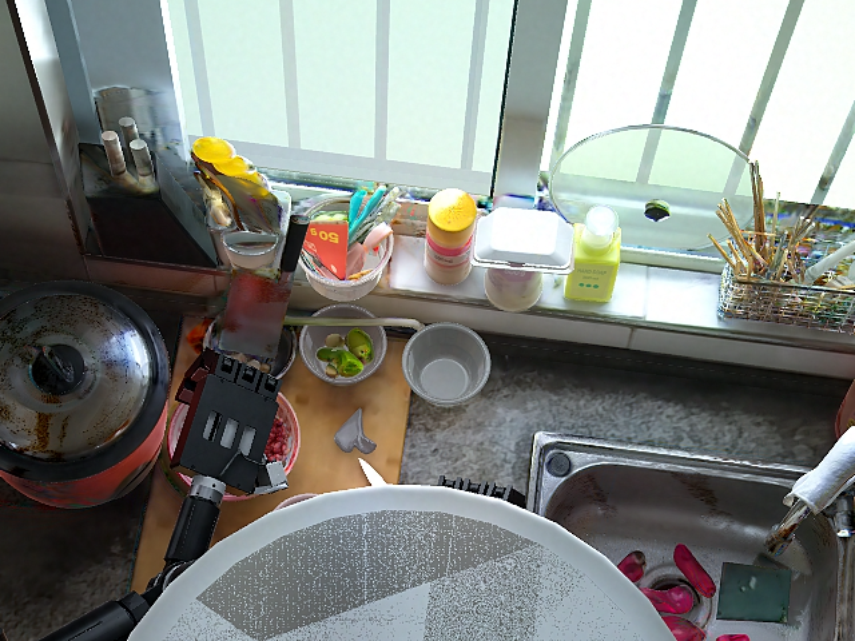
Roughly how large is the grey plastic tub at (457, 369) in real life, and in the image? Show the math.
Physical size ≈ 12.4 cm
Edges: (402, 363), (490, 363)
Size in pixels = 490 − 402 = 88 px
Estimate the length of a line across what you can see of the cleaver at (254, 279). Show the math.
Physical size ≈ 8.5 cm
Edges: (231, 274), (291, 289)
Size in pixels = √((291 − 231)² + (289 − 274)²) = 62 px
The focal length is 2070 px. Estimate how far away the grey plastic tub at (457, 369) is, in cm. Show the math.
Depth = focal length × physical size / size in pixels = 2070 × 12.4 / 88 = 291.7 cm
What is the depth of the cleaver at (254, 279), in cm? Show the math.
Depth = focal length × physical size / size in pixels = 2070 × 8.5 / 62 = 283.8 cm
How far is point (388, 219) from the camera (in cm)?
281.7
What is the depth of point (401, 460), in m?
2.908
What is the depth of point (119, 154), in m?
2.660
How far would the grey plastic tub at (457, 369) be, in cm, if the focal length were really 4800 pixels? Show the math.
Depth = focal length × physical size / size in pixels = 4800 × 12.4 / 88 = 676.4 cm
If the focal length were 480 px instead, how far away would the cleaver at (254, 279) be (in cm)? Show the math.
Depth = focal length × physical size / size in pixels = 480 × 8.5 / 62 = 65.8 cm
